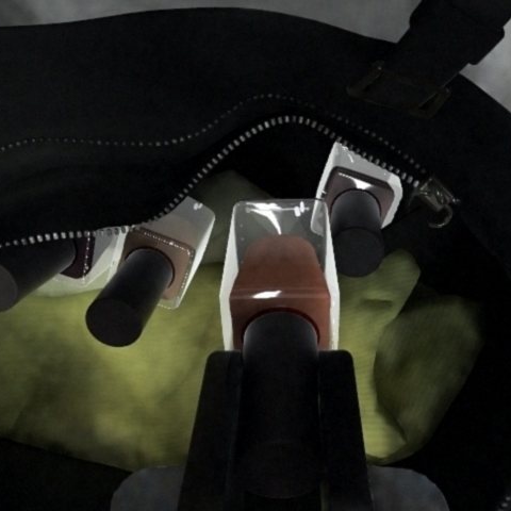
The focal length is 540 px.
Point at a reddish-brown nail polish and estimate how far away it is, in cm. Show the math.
Pixel: (294, 277)
Edge pixels: (222, 275), (336, 273)
Size in the image = sqrt((336 - 222)^2 + (275 - 273)^2) = 114 px
Physical size ≈ 2.6 cm
Distance from the camera = focal length * physical size / size in the image = 540 * 2.6 / 114 = 12.3 cm
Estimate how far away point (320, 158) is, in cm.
23.5
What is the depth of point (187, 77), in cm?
14.2
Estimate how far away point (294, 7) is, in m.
0.22
